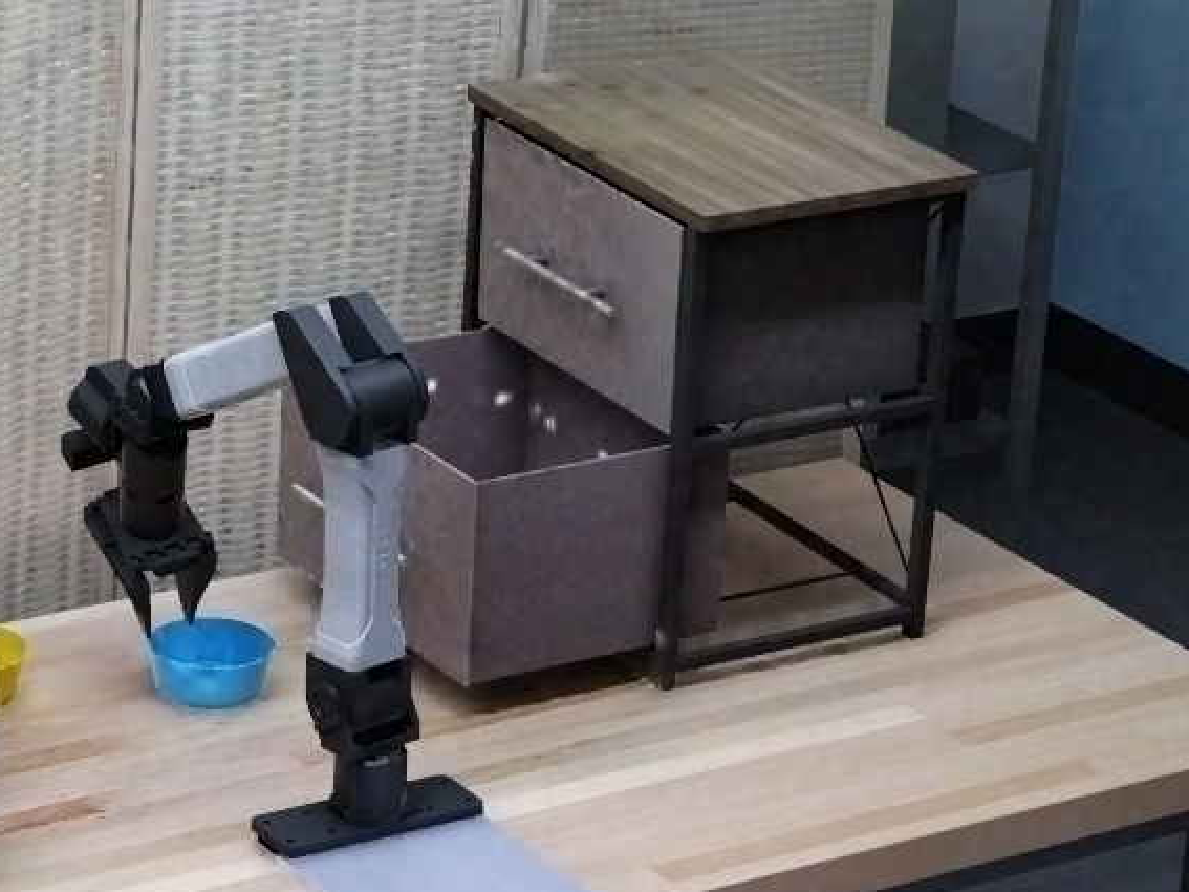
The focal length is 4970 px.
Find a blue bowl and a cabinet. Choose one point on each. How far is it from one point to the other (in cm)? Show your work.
Blue bowl: at (202, 657), depth: about 459.0 cm
Cabinet: at (554, 536), depth: about 448.2 cm
Difference across the image: about 34.1 cm
Depth difference = 459.0 - 448.2 = 10.8 cm
Total distance = sqrt(difference across the image^2 + depth difference^2) = sqrt(34.1^2 + 10.8^2) = 35.8 cm
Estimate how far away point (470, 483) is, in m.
4.411
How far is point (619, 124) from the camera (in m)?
4.617
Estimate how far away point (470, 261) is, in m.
4.756
